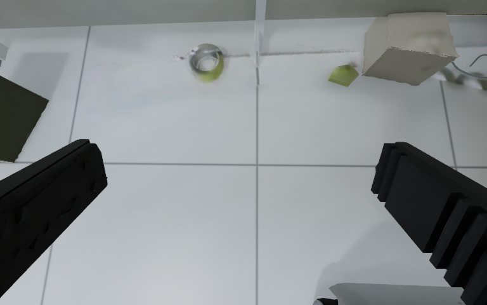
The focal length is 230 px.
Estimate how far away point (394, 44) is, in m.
0.631
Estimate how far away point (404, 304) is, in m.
0.471
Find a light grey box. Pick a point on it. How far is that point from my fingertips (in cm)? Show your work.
Where the fingertips would meet: pixel (241, 165), depth ≈ 7.1 cm
Light grey box: pixel (422, 42), depth ≈ 62.7 cm
Forward = object depth − fingertip depth = 62.7 − 7.1 = 55.6 cm
Right of the fingertips ≈ 48.0 cm
Down from the fingertips ≈ -29.8 cm
Total distance = √(forward² + right² + down²) = √(55.6² + 48.0² + (-29.8)²) = 79.3 cm
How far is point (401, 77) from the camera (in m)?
0.742
